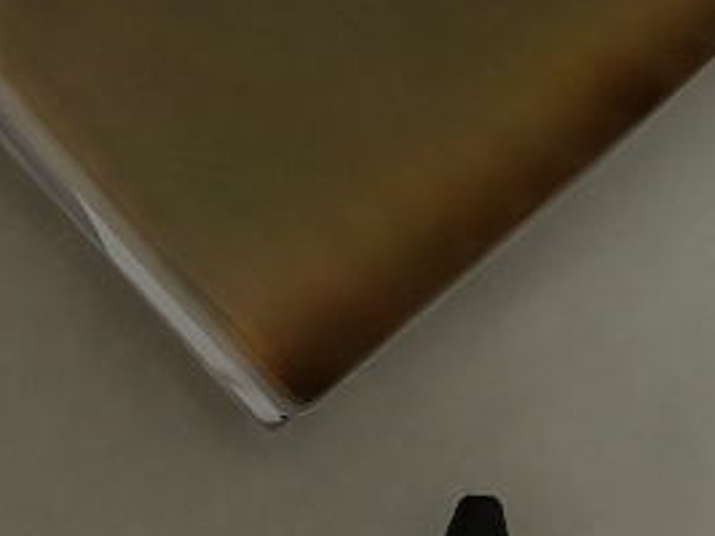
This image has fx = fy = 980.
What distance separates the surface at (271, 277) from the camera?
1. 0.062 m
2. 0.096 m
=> 2
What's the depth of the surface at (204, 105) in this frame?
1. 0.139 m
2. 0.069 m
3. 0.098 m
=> 3
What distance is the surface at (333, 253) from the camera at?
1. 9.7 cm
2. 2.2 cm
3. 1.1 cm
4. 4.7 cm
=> 1
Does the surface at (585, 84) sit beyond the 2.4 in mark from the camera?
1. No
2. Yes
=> 2
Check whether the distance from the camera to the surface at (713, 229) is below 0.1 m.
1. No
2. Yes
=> 1
